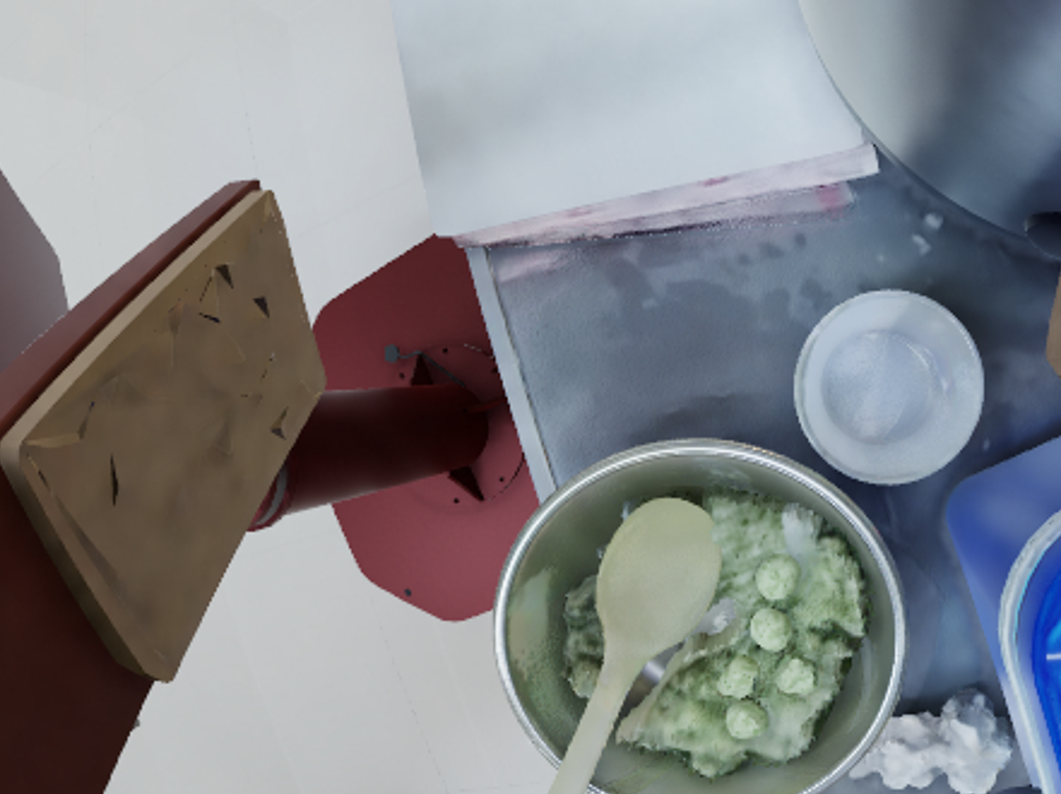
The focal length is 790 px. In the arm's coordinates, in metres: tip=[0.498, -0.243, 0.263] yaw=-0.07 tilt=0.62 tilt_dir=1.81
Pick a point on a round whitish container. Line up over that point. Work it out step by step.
Round whitish container: at (915, 374)
Going straight down, the gripper lands at: (818, 337)
Gap right in the picture ~ 0.055 m
Gap up in the picture ~ -0.023 m
Picture right, in the arm's axes = (cos(yaw), sin(yaw)) = (cos(-0.07), sin(-0.07)) = (0.998, -0.070)
Picture up, in the arm's axes = (-sin(yaw), cos(yaw)) = (0.070, 0.998)
Move = gap right * picture right + gap up * picture up = 0.055 * (0.998, -0.070) + (-0.023) * (0.070, 0.998) = (0.053, -0.027) m
New position = tip + move = (0.498, -0.243) + (0.053, -0.027) = (0.551, -0.270) m
Length of the move = sqrt(0.053**2 + (-0.027)**2) = 0.059 m
Lined up before moving (within 0.02 m)? 0.059 >= 0.02, so no
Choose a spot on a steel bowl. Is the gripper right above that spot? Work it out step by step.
Steel bowl: at (556, 715)
Going straight down, the gripper lands at: (818, 337)
Gap right in the picture ~ -0.146 m
Gap up in the picture ~ -0.209 m
Picture right, in the arm's axes = (cos(yaw), sin(yaw)) = (cos(-0.07), sin(-0.07)) = (0.998, -0.070)
Picture up, in the arm's axes = (-sin(yaw), cos(yaw)) = (0.070, 0.998)
Move = gap right * picture right + gap up * picture up = -0.146 * (0.998, -0.070) + (-0.209) * (0.070, 0.998) = (-0.160, -0.198) m
New position = tip + move = (0.498, -0.243) + (-0.160, -0.198) = (0.338, -0.441) m
Length of the move = sqrt((-0.160)**2 + (-0.198)**2) = 0.255 m
Lined up (within 0.02 m)? 0.255 >= 0.02, so no
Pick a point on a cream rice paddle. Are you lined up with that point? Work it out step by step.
Cream rice paddle: at (660, 564)
Going straight down, the gripper lands at: (818, 337)
Gap right in the picture ~ -0.089 m
Gap up in the picture ~ -0.122 m
Picture right, in the arm's axes = (cos(yaw), sin(yaw)) = (cos(-0.07), sin(-0.07)) = (0.998, -0.070)
Picture up, in the arm's axes = (-sin(yaw), cos(yaw)) = (0.070, 0.998)
Move = gap right * picture right + gap up * picture up = -0.089 * (0.998, -0.070) + (-0.122) * (0.070, 0.998) = (-0.097, -0.116) m
New position = tip + move = (0.498, -0.243) + (-0.097, -0.116) = (0.401, -0.359) m
Length of the move = sqrt((-0.097)**2 + (-0.116)**2) = 0.151 m
Lined up (within 0.02 m)? 0.151 >= 0.02, so no
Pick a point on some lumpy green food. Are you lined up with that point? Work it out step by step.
Lumpy green food: at (677, 723)
Going straight down, the gripper lands at: (818, 337)
Gap right in the picture ~ -0.081 m
Gap up in the picture ~ -0.217 m
Picture right, in the arm's axes = (cos(yaw), sin(yaw)) = (cos(-0.07), sin(-0.07)) = (0.998, -0.070)
Picture up, in the arm's axes = (-sin(yaw), cos(yaw)) = (0.070, 0.998)
Move = gap right * picture right + gap up * picture up = -0.081 * (0.998, -0.070) + (-0.217) * (0.070, 0.998) = (-0.096, -0.211) m
New position = tip + move = (0.498, -0.243) + (-0.096, -0.211) = (0.402, -0.454) m
Length of the move = sqrt((-0.096)**2 + (-0.211)**2) = 0.232 m
Lined up (within 0.02 m)? 0.232 >= 0.02, so no
